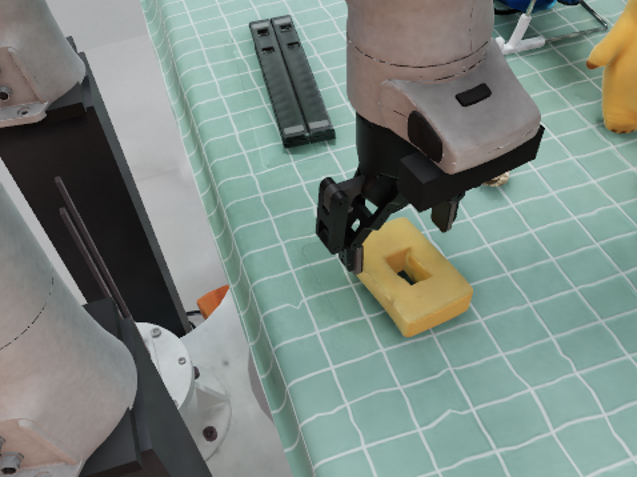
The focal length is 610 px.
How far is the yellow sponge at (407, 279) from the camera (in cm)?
54.7
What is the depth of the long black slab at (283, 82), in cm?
75.9
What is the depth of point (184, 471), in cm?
63.9
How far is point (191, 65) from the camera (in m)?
0.817
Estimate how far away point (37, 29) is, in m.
0.730
